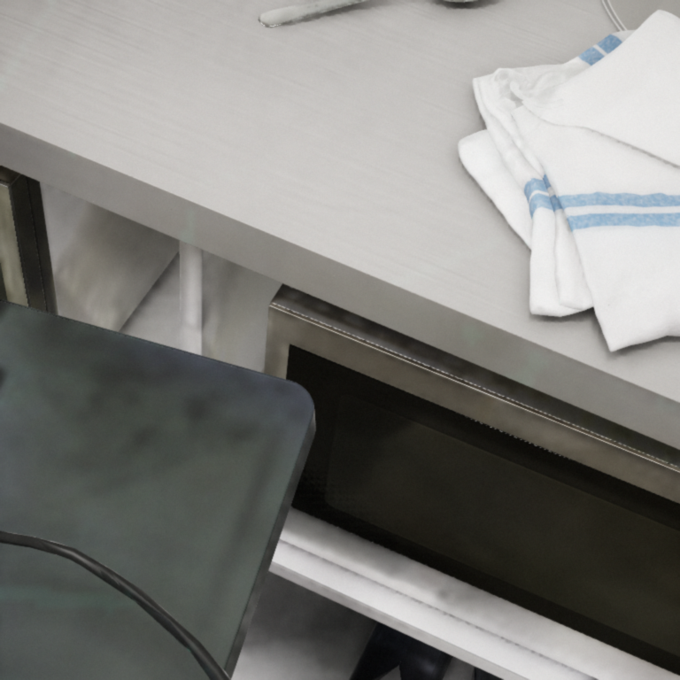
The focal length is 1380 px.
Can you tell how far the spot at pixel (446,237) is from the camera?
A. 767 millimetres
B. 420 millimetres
A
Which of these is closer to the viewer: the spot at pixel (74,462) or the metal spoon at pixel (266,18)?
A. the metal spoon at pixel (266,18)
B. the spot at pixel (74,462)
B
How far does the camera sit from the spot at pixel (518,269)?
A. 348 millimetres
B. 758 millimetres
B
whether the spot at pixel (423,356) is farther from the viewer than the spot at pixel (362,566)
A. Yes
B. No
B
